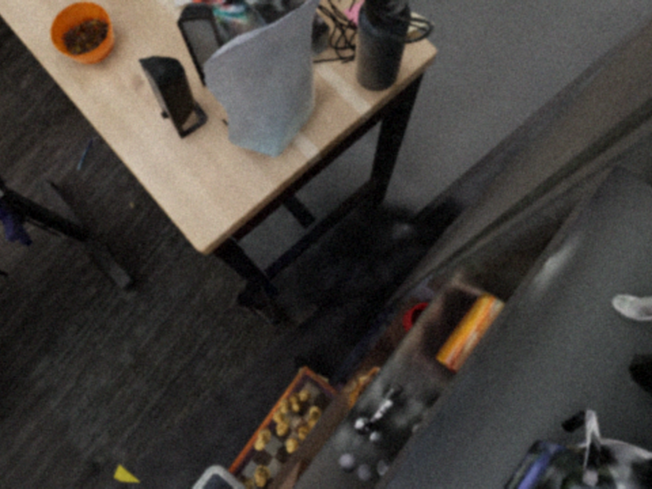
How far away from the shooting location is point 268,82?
721 millimetres

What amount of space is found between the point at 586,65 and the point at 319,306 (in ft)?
4.820

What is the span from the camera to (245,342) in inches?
69.82

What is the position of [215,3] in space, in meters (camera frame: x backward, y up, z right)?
(-0.819, 0.420, -0.194)

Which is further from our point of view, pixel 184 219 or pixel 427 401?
pixel 184 219

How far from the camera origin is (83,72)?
0.931 m

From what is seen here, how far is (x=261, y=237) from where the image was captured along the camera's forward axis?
1857 millimetres

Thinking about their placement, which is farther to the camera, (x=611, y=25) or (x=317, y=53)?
(x=611, y=25)

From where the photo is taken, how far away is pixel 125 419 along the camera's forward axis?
172.1 cm

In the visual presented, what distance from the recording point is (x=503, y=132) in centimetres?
193.5

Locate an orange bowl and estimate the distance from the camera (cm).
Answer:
(68, 22), 92.7 cm

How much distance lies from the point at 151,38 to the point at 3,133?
144.6 centimetres

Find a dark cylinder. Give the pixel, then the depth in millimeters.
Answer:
[389,42], 762 millimeters

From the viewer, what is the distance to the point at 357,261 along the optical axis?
6.013 feet

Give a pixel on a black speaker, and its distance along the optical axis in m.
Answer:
(169, 95), 0.771 m

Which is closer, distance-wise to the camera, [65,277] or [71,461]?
[71,461]

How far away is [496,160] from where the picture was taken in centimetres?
191.0

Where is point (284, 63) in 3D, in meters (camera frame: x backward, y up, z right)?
(-0.711, 0.272, -0.063)

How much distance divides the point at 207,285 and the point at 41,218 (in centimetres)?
61.5

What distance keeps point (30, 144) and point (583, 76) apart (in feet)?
7.574
